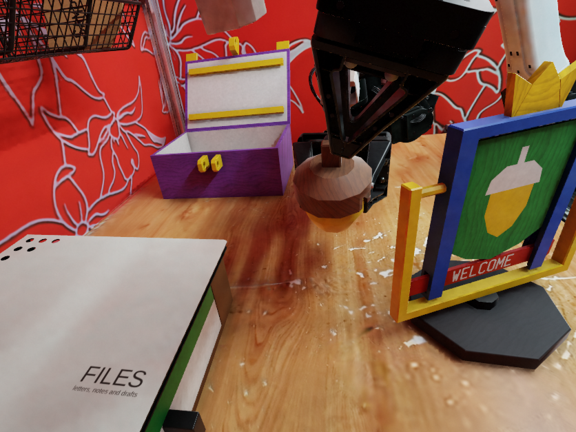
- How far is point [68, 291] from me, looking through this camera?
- Roughly 26.2 centimetres
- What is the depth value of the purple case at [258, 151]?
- Roughly 55.4 centimetres
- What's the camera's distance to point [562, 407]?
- Roughly 24.2 centimetres
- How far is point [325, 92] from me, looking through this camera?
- Roughly 18.5 centimetres
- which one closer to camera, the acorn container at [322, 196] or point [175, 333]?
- Point [175, 333]
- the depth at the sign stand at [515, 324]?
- Roughly 29.0 centimetres
